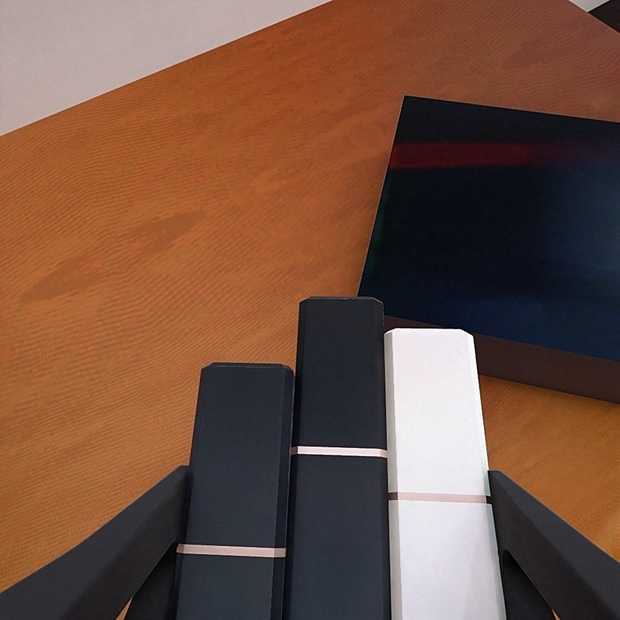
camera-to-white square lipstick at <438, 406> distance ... 10.5 cm.
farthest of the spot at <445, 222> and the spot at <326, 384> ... The spot at <445, 222>.
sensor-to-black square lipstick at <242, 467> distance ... 9.8 cm.
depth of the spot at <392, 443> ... 10.3 cm.
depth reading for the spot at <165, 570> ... 9.2 cm.
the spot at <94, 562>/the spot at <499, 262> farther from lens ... The spot at <499, 262>.
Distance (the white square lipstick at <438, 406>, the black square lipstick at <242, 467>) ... 4.3 cm.
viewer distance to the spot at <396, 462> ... 10.0 cm.
